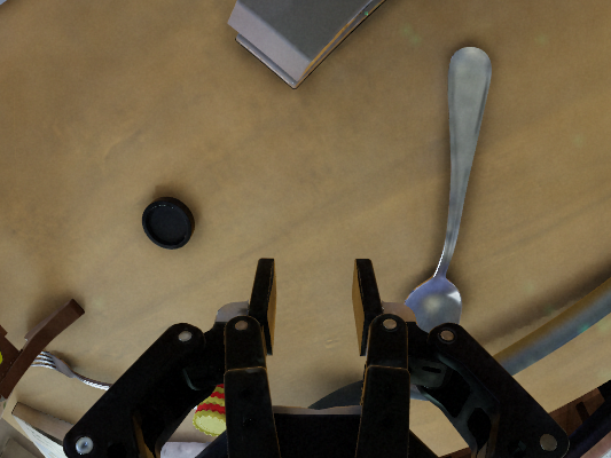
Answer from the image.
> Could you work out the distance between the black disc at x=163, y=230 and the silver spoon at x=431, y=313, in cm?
17.2 cm.
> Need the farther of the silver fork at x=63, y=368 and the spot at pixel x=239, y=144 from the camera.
The silver fork at x=63, y=368.
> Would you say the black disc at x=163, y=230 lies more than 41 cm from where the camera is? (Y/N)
N.
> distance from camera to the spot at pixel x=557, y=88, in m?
0.151 m.
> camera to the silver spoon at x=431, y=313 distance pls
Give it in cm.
21.8 cm.
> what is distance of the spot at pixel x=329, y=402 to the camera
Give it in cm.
24.4 cm.
